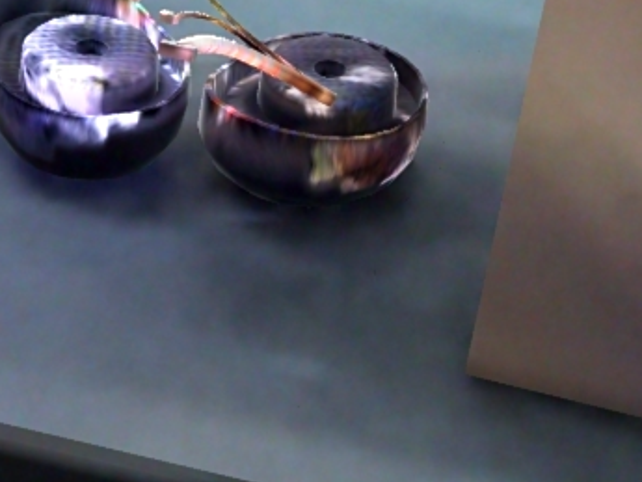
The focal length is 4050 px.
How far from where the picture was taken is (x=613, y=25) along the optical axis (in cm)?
117.4

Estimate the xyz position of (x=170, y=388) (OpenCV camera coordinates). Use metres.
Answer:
(-0.046, 0.045, 1.243)

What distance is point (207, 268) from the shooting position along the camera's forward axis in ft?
4.257

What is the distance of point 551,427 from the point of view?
1244 millimetres

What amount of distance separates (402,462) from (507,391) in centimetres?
5.2

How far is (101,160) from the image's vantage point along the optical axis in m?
1.314

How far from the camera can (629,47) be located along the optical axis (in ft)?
3.860

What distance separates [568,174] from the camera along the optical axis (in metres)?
1.208

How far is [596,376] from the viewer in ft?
4.094

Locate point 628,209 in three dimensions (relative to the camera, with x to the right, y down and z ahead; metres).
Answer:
(0.092, -0.009, 1.209)

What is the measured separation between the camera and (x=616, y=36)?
3.857 feet

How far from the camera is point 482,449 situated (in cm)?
123.1

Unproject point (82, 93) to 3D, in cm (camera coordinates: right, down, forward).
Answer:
(-7.7, -4.8, 131.1)
